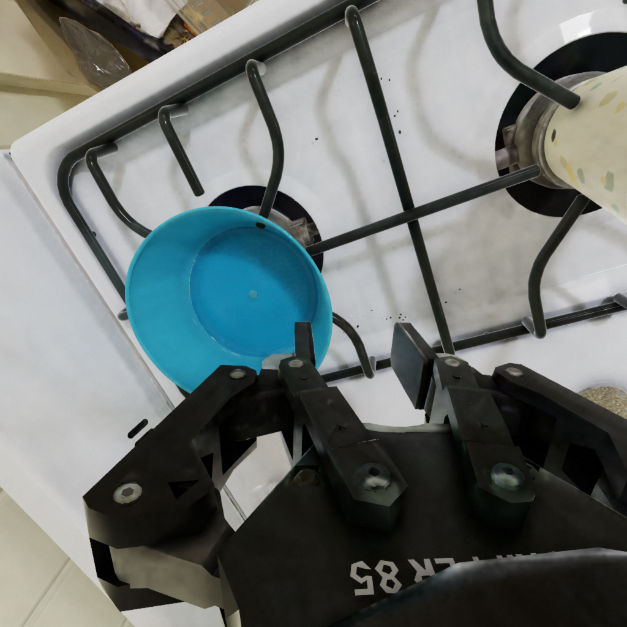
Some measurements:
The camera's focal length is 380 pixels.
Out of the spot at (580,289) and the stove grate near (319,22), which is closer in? The stove grate near (319,22)
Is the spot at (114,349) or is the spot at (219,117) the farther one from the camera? The spot at (114,349)
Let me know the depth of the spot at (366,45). 18.6 centimeters
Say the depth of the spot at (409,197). 22.1 centimeters
